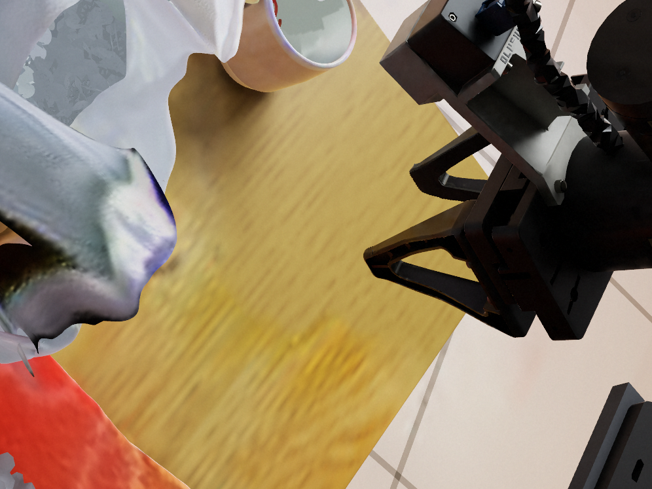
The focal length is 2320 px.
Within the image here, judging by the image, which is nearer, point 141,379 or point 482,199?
point 482,199

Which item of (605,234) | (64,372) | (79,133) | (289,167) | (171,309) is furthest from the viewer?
(289,167)

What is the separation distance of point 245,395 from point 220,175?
0.364 feet

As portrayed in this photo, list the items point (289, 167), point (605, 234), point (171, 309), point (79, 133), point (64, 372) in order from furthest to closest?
1. point (289, 167)
2. point (171, 309)
3. point (64, 372)
4. point (605, 234)
5. point (79, 133)

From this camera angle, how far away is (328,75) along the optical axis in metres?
1.223

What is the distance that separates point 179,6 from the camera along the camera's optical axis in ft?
3.082

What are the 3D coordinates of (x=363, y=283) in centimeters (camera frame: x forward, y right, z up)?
(120.3, 2.0, -2.0)

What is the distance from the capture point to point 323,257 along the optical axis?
118.7cm

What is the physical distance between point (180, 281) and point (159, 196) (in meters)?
0.297

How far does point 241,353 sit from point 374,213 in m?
0.132

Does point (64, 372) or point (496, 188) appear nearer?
point (496, 188)

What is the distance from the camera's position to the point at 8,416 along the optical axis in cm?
100.8

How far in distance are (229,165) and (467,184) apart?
0.170 m

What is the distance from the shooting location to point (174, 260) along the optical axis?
1.117 meters

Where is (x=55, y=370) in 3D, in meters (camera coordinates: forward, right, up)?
(1.030, -0.120, -0.056)

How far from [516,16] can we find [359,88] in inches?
13.92

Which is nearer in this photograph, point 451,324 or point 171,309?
point 171,309

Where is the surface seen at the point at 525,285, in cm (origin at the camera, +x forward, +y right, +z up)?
(93.7, 8.0, -1.7)

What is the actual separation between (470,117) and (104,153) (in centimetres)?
16.2

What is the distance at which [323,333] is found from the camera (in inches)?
46.23

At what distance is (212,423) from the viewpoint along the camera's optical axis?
1.108 m

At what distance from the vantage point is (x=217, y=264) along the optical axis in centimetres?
113.5

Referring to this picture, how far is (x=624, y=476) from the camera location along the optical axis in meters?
1.267
